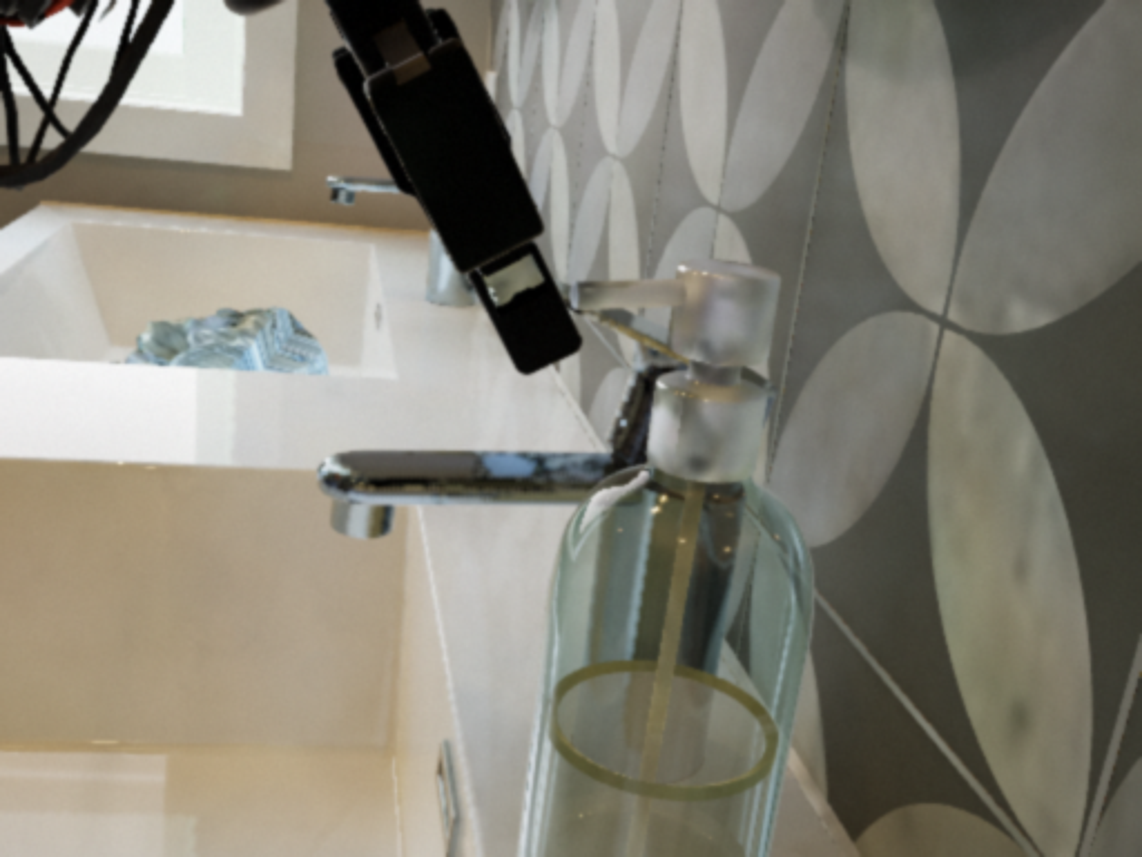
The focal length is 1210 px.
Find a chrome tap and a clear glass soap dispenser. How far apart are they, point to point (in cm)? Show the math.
Chrome tap: at (349, 474), depth ≈ 38.1 cm
Clear glass soap dispenser: at (665, 552), depth ≈ 30.7 cm
Difference in the image plane ≈ 9.6 cm
Depth difference = 38.1 − 30.7 = 7.4 cm
Total distance = √(difference in the image plane² + depth difference²) = √(9.6² + 7.4²) = 12.1 cm
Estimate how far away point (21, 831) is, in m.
0.546
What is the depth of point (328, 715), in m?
0.640
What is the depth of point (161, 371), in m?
0.823
